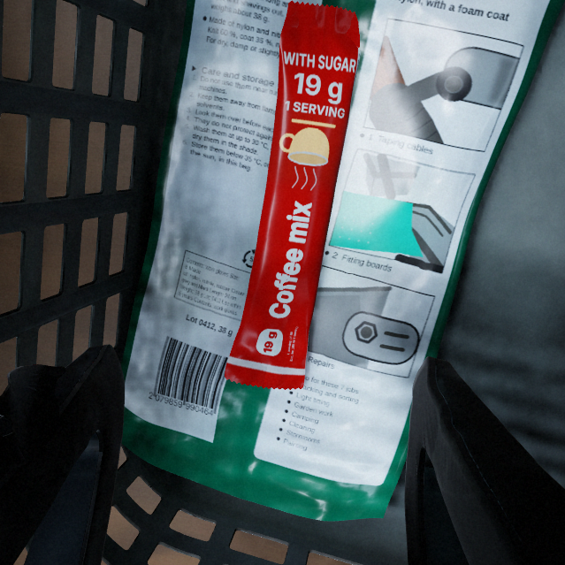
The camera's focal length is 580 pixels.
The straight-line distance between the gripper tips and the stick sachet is 14.1 cm.
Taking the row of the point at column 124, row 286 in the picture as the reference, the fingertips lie below it.
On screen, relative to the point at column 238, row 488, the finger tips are higher.
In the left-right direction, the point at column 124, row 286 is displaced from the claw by 6.7 cm to the left.
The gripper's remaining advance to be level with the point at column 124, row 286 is 13.0 cm.
